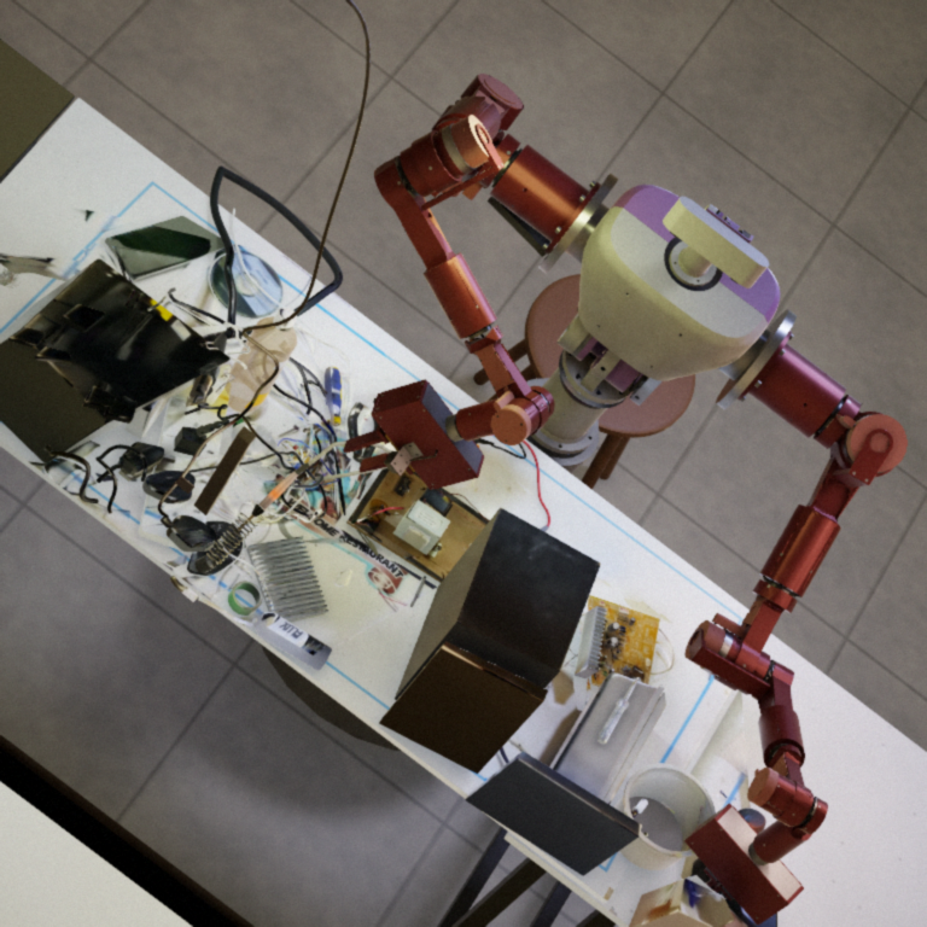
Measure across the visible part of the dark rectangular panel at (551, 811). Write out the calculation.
Real size ≈ 21.0 cm
Endpoints: (493, 774), (616, 853)
Apparent size = √((616 - 493)² + (853 - 774)²) = 146 px
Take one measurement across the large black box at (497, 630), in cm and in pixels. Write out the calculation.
Real size ≈ 35.6 cm
Endpoints: (435, 752), (547, 533)
Apparent size = √((547 - 435)² + (752 - 533)²) = 246 px
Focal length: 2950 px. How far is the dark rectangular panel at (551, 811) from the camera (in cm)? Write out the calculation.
Distance from the camera = focal length · real size / apparent size = 2950 · 21.0 / 146 = 424.3 cm
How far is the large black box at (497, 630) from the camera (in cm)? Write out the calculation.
Distance from the camera = focal length · real size / apparent size = 2950 · 35.6 / 246 = 426.9 cm
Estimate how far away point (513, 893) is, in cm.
445.7
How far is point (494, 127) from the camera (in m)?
4.161
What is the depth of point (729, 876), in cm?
423.3
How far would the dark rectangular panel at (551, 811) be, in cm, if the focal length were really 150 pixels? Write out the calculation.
Distance from the camera = focal length · real size / apparent size = 150 · 21.0 / 146 = 21.6 cm
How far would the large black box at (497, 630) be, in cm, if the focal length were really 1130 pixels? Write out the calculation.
Distance from the camera = focal length · real size / apparent size = 1130 · 35.6 / 246 = 163.5 cm
